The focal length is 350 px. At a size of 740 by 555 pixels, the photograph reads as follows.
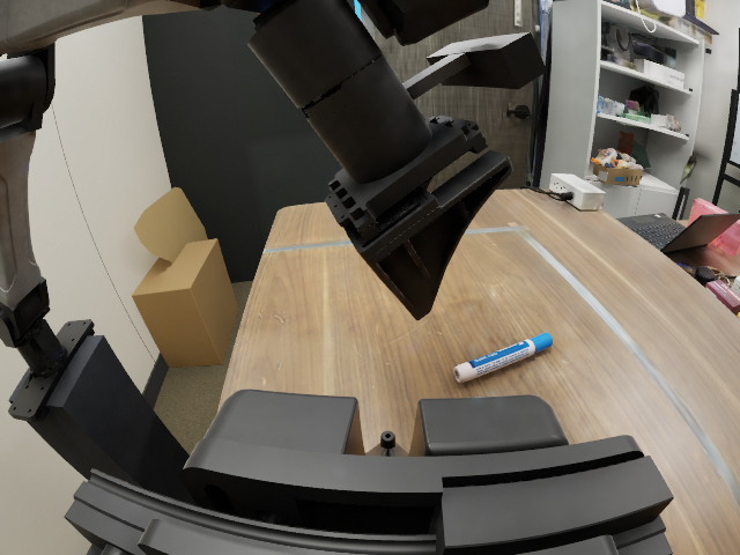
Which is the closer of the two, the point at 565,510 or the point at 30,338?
the point at 565,510

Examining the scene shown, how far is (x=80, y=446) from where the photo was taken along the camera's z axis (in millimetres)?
336

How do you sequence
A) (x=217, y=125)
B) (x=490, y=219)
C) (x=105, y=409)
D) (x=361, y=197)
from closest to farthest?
(x=361, y=197) < (x=105, y=409) < (x=490, y=219) < (x=217, y=125)

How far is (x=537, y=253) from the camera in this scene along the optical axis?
1.697ft

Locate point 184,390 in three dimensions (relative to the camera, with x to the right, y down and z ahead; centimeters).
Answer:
(-85.6, 52.0, 138.7)

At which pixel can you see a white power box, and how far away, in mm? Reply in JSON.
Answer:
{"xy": [587, 197], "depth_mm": 642}

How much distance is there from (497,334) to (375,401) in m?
0.161

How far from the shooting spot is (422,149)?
17.9 centimetres

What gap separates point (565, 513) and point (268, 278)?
508 millimetres

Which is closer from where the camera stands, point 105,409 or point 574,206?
point 105,409

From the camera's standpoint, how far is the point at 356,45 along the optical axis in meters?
0.143

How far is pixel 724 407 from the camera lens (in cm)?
22.0

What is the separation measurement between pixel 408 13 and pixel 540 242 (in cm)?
50.7

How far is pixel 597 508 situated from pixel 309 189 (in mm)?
1959

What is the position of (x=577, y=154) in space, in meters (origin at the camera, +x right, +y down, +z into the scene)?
(1.116, -0.662, 1.556)

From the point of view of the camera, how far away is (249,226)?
1949 millimetres

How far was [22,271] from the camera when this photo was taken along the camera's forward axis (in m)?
0.247

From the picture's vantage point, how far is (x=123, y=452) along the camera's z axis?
0.384m
